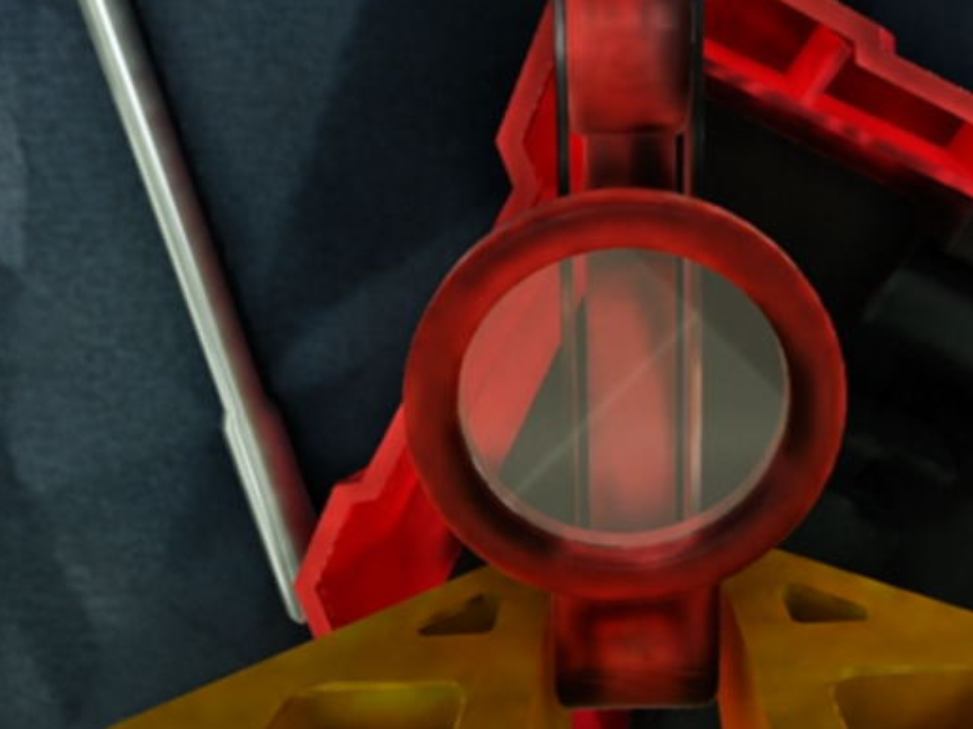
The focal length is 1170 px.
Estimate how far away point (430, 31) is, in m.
0.125
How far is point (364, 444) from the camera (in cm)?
14.0
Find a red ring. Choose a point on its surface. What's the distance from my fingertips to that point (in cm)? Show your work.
Where the fingertips would meet: at (633, 600), depth ≈ 9.4 cm
Red ring: at (638, 309), depth ≈ 7.3 cm
Ahead = object depth − fingertip depth = 7.3 − 9.4 = -2.1 cm
Right of the fingertips ≈ -0.1 cm
Down from the fingertips ≈ -2.5 cm
Distance = √(ahead² + right² + down²) = √((-2.1)² + (-0.1)² + (-2.5)²) = 3.3 cm
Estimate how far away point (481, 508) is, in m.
0.075
